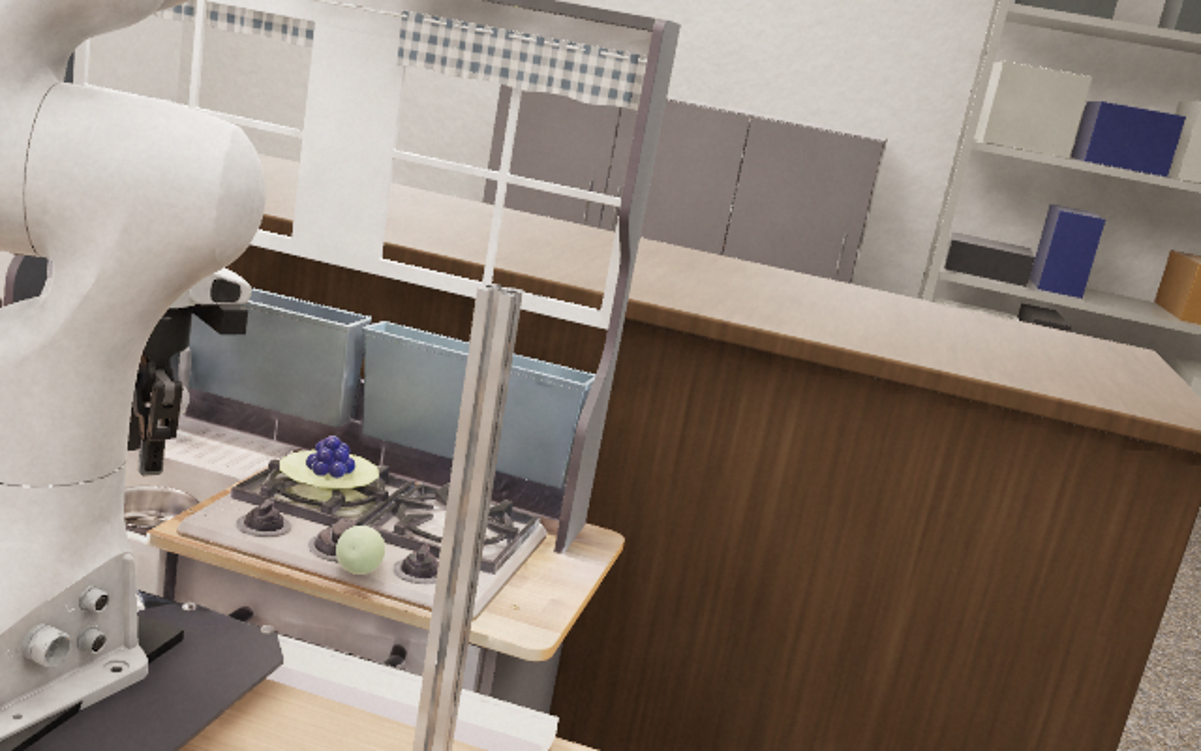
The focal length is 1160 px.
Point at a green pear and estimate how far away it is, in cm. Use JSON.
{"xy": [370, 545], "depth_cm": 100.4}
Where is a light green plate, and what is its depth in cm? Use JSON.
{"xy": [364, 472], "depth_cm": 118.1}
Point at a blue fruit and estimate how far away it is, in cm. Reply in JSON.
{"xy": [325, 462], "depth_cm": 114.8}
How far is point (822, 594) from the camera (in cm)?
134.1
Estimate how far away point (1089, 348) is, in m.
1.536
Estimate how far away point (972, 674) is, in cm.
131.6
